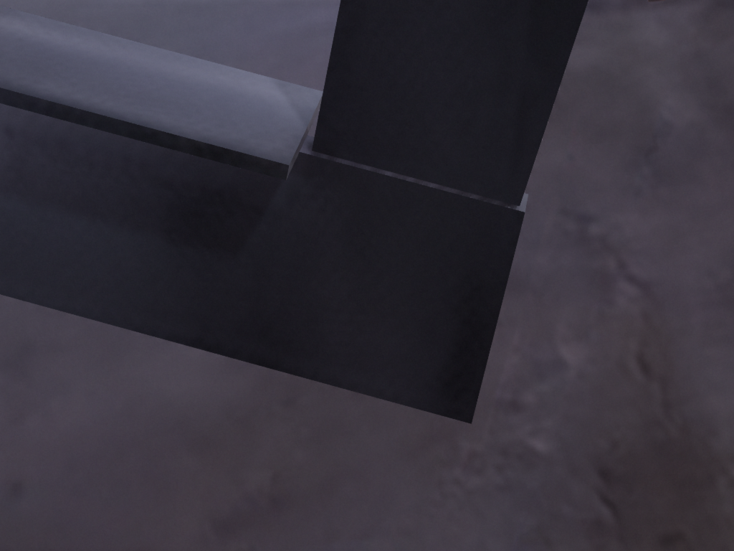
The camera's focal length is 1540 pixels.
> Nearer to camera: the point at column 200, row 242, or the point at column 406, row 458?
the point at column 200, row 242
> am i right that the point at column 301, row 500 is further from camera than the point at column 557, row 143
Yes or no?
no
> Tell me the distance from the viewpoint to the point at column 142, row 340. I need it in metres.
1.50m
